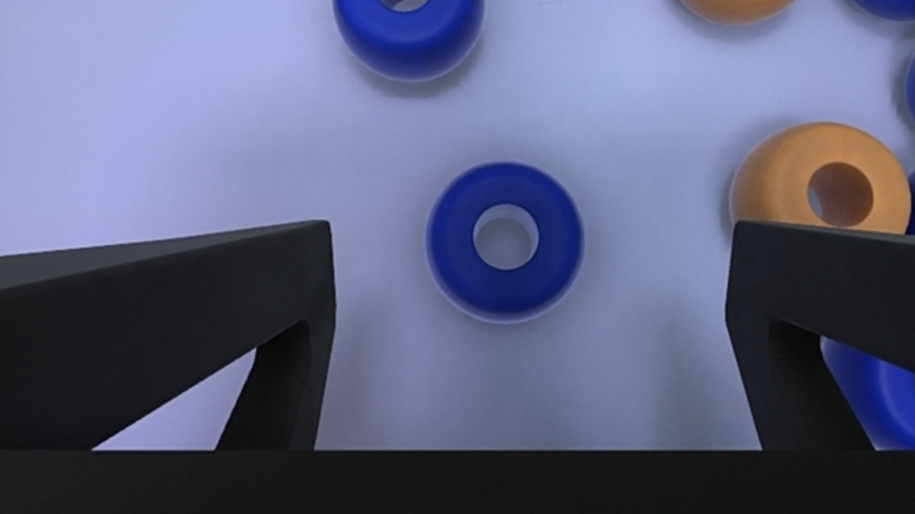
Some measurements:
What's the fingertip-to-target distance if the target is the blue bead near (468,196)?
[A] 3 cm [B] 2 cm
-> A
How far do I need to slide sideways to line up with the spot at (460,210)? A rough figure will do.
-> 1 cm left.
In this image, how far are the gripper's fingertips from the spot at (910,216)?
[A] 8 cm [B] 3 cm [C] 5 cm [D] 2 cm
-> A
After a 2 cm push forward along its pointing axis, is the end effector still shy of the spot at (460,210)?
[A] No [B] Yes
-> B
